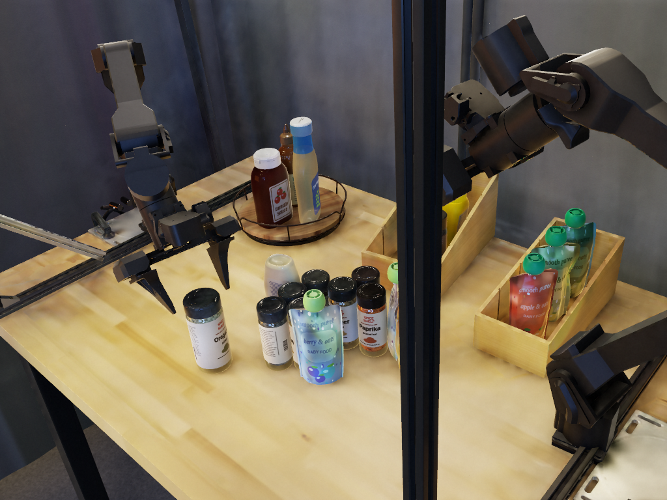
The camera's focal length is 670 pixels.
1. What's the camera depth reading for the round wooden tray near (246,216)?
139.8 cm
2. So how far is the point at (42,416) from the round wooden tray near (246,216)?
100.8 cm
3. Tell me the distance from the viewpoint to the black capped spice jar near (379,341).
102.1 cm
